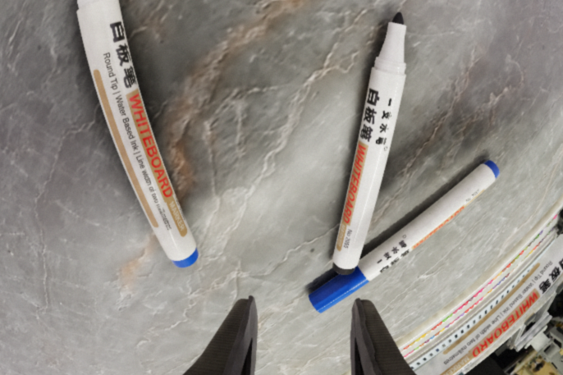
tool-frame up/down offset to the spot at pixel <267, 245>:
0.011 m down
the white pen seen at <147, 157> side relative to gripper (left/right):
left
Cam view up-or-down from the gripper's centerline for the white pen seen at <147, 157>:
up
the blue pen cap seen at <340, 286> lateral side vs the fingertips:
right
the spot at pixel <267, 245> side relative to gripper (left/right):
left
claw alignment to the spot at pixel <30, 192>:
0.111 m left and 0.040 m up
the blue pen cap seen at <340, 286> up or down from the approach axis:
down
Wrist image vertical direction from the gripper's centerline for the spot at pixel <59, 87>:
up
